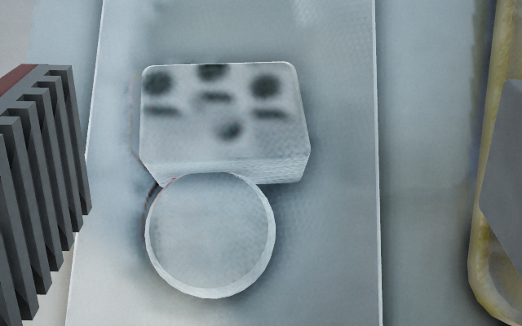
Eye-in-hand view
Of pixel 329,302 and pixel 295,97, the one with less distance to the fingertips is pixel 295,97.
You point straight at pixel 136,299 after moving 2.8 cm to the left and 4.5 cm down.
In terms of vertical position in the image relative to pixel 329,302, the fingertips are further up.
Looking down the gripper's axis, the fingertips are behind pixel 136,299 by 2.2 cm.
